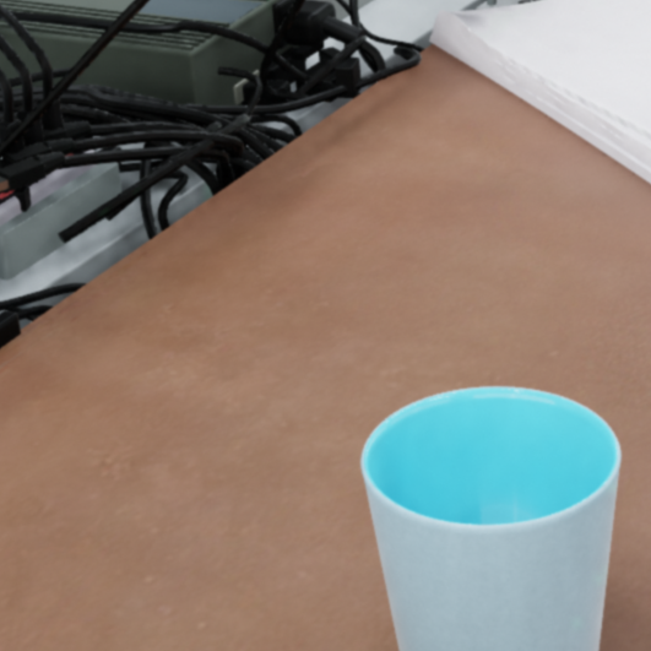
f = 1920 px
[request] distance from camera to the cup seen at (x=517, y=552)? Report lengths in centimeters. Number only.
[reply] 52.8
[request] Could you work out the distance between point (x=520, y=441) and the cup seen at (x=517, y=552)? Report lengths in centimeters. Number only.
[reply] 6.9
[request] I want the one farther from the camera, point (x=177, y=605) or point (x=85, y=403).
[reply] point (x=85, y=403)
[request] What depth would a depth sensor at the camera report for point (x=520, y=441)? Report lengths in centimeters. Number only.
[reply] 59.1
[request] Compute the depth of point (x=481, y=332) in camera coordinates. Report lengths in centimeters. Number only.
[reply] 78.3
